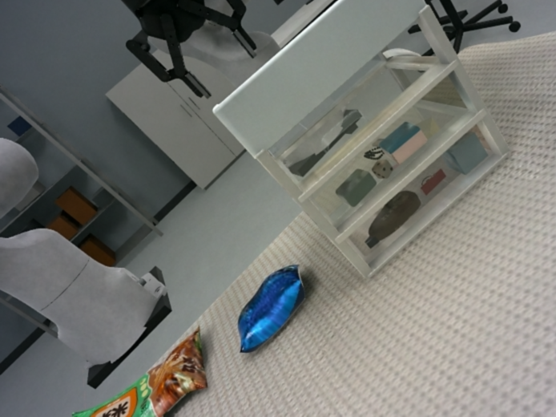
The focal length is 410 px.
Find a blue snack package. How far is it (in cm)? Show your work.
Position in the image: (270, 309)
Edges: (240, 344), (299, 271)
Apparent size = √((299 - 240)² + (344 - 271)²) = 94 px
Physical size ≈ 10.8 cm
Depth = focal length · physical size / apparent size = 410 · 10.8 / 94 = 47.1 cm
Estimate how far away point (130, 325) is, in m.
0.687
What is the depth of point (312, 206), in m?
0.404
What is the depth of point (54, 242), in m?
0.653
